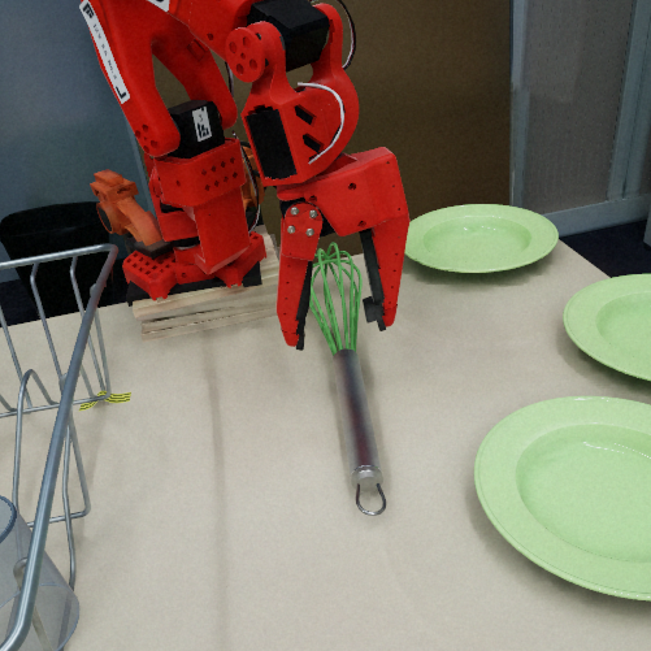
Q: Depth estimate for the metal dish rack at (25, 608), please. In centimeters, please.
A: 18.7 centimetres
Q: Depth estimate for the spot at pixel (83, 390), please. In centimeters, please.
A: 44.6 centimetres
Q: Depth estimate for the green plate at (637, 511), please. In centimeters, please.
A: 31.1 centimetres
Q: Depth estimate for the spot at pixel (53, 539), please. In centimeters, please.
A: 33.3 centimetres
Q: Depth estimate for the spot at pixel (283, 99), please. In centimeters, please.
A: 31.1 centimetres
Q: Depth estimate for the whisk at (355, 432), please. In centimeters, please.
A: 35.4 centimetres
